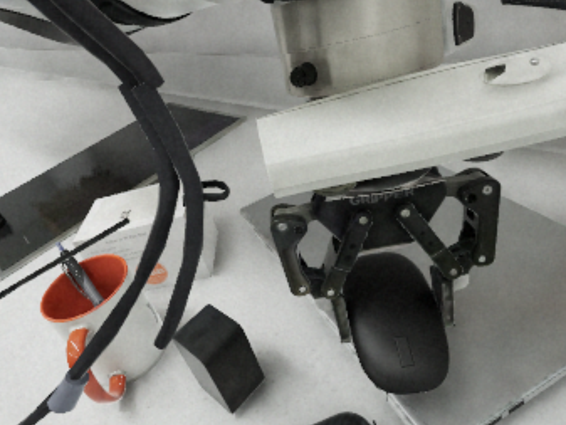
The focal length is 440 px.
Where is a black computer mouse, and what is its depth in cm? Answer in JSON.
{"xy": [403, 330], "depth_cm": 29.0}
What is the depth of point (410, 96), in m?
0.18
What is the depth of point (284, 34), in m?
0.23
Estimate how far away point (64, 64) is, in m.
1.60
